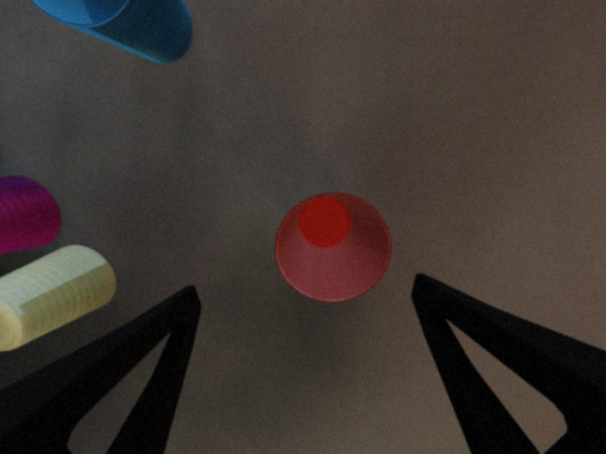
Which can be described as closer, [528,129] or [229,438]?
[528,129]

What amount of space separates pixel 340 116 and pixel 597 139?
8.69 inches

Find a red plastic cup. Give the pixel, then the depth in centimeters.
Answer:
(337, 254), 22.4 centimeters

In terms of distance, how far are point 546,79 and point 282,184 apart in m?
0.236

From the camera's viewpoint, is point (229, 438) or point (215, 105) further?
point (229, 438)

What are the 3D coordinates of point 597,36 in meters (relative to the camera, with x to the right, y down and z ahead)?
(0.230, -0.150, 0.199)

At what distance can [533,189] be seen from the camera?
22.8 centimetres

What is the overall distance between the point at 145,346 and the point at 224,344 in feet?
0.753

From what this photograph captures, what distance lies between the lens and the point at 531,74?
206mm

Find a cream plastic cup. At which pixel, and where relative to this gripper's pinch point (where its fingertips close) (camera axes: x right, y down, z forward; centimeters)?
(56,282), offset (-21.9, 2.0, 9.8)

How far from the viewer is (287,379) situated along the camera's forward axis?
28.6cm

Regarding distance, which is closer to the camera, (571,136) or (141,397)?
(141,397)

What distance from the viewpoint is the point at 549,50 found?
20.2 cm

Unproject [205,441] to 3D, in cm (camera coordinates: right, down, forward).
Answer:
(-12.9, 28.0, 31.2)

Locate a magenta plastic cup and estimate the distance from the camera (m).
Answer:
[9, 207], 0.204 m

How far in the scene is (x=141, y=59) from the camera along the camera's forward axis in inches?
8.16

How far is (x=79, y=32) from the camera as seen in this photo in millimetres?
203

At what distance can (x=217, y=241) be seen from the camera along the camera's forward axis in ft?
0.807

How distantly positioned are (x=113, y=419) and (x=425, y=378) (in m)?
0.395

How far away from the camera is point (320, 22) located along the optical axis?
0.199 metres
